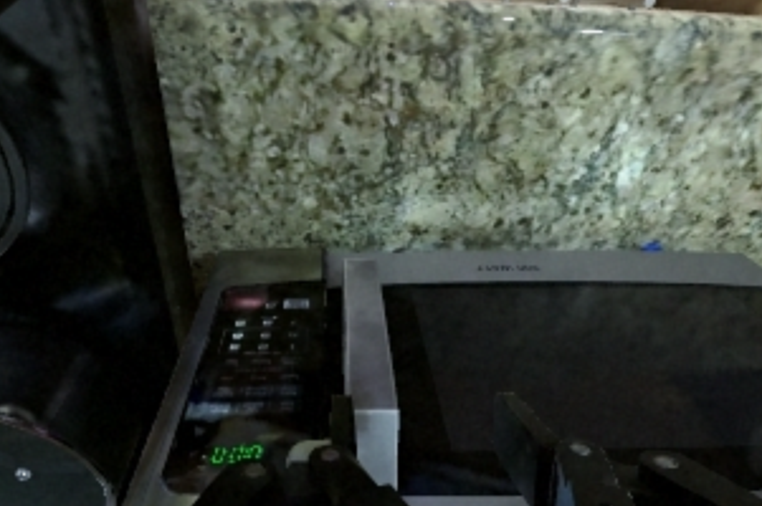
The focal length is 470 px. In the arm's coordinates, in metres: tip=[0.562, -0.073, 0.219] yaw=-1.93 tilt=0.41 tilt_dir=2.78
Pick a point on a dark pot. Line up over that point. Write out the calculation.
Dark pot: pixel (72, 375)
Going straight down, the gripper lands at: (367, 156)
Offset right in the picture ≈ -0.239 m
Offset up in the picture ≈ -0.145 m
Picture right, in the arm's axes = (cos(yaw), sin(yaw)) = (cos(-1.93), sin(-1.93)) = (-0.352, -0.936)
Picture up, in the arm's axes = (-sin(yaw), cos(yaw)) = (0.936, -0.352)
Move = offset right × picture right + offset up × picture up = -0.239 × (-0.352, -0.936) + (-0.145) × (0.936, -0.352) = (-0.052, 0.275) m
Goal = tip + move = (0.562, -0.073) + (-0.052, 0.275) = (0.510, 0.202) m
Distance to move = √((-0.052)² + 0.275²) = 0.280 m
Lined up to begin with (within 0.02 m)? 0.280 ≥ 0.02, so no
